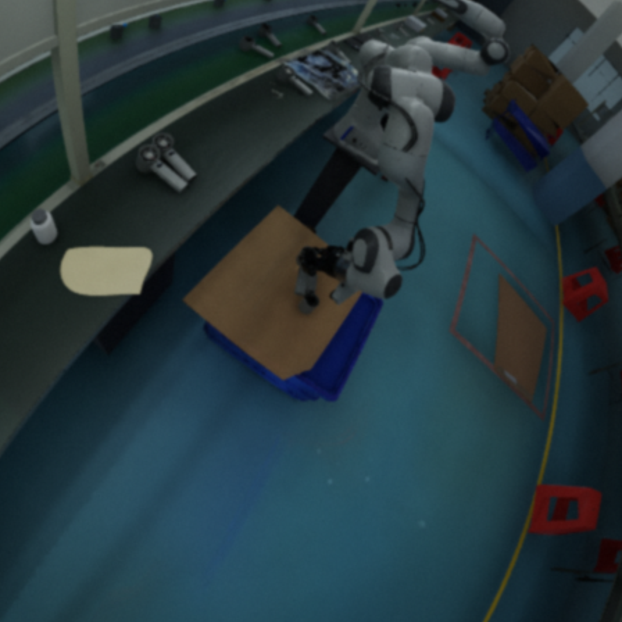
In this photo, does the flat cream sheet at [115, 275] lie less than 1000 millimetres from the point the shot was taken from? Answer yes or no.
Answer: Yes
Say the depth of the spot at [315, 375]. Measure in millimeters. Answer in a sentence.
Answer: That's 1234 millimetres.
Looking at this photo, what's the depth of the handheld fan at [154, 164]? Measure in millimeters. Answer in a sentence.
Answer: It's roughly 743 millimetres from the lens.
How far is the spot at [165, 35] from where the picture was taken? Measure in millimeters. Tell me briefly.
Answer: Around 1026 millimetres.
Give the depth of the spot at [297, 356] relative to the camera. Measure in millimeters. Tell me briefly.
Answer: Close to 1116 millimetres.
